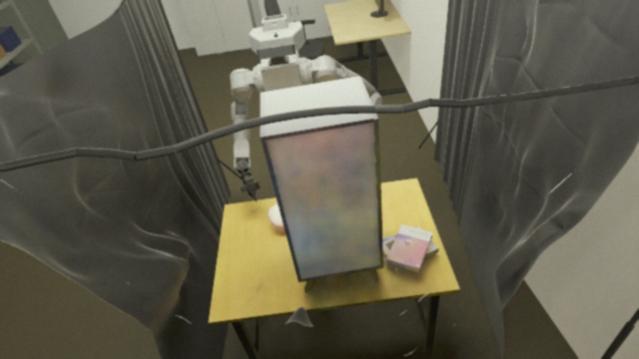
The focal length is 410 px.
Camera distance of the surface at (x=101, y=177)?
[A] 5.8 feet
[B] 26.2 feet
[C] 2.7 feet
[D] 12.3 feet
A
Any idea how far the surface at (x=242, y=144) is from the surface at (x=292, y=277)?
[A] 4.2 feet
[B] 6.8 feet
[C] 2.7 feet
[D] 1.7 feet
C
what depth is the surface at (x=242, y=144) at
[A] 7.6 feet
[B] 13.9 feet
A
In this picture, how far from the camera is the surface at (x=494, y=107)?
[A] 7.2 feet
[B] 14.1 feet
A
What's the distance from my viewpoint to the surface at (x=337, y=311)?
[A] 8.8 feet
[B] 15.2 feet
A
Depth estimate for the surface at (x=534, y=126), please.
[A] 8.6 feet
[B] 6.0 feet
[C] 12.1 feet
B
So how far is the surface at (x=101, y=177) from the surface at (x=494, y=107)?
[A] 10.3 feet
[B] 6.5 feet
[C] 4.1 feet
[D] 2.6 feet
B
Ranking the surface at (x=292, y=277) and the surface at (x=91, y=238) by distance from the camera, which comes out farther?
[A] the surface at (x=91, y=238)
[B] the surface at (x=292, y=277)
B
